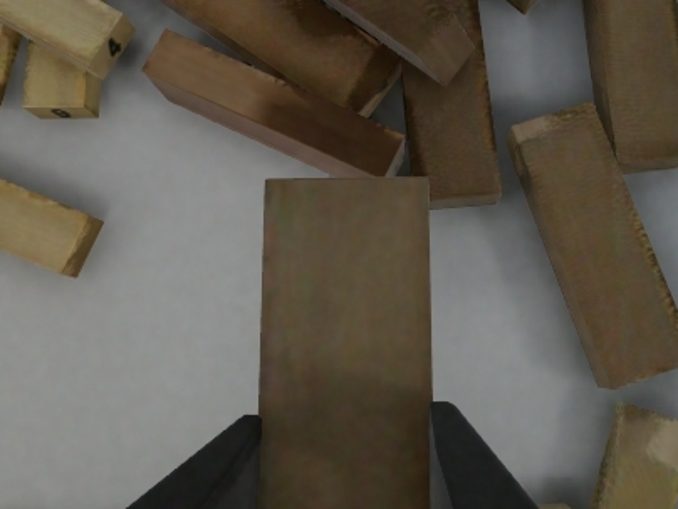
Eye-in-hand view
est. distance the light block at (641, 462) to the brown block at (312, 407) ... 11.0 cm
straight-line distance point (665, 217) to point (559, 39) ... 5.8 cm
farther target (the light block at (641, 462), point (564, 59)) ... point (564, 59)
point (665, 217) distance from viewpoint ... 18.2 cm
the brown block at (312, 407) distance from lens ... 9.2 cm
